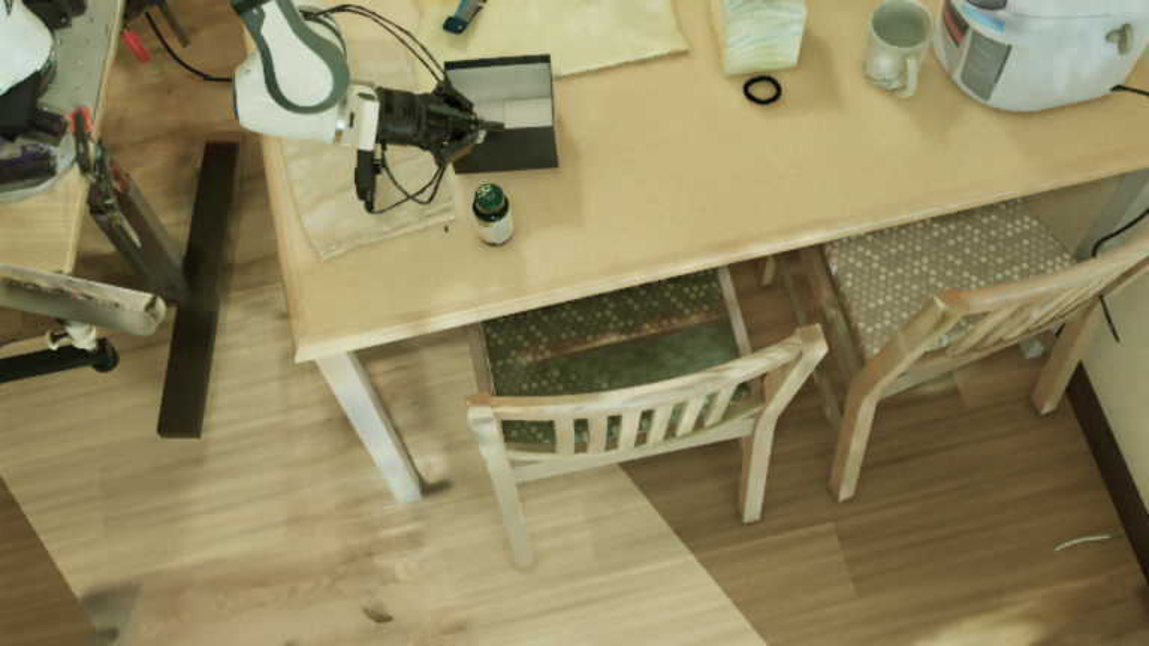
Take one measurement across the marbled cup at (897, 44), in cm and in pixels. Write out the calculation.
Actual size ≈ 8.6 cm
Endpoints: (866, 34), (924, 54)
Size in the image = sqrt((924 - 866)^2 + (54 - 34)^2) = 61 px
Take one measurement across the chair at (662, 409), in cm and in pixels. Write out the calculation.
Actual size ≈ 46.7 cm
Endpoints: (480, 452), (807, 376)
Size in the image = sqrt((807 - 480)^2 + (452 - 376)^2) = 336 px
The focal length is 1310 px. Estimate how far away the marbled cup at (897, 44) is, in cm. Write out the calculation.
Depth = focal length * actual size / size in the image = 1310 * 8.6 / 61 = 184.7 cm
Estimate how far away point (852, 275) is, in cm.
217.9
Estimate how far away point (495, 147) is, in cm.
182.8
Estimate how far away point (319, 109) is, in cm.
159.4
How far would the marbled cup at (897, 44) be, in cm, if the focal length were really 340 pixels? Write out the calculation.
Depth = focal length * actual size / size in the image = 340 * 8.6 / 61 = 47.9 cm
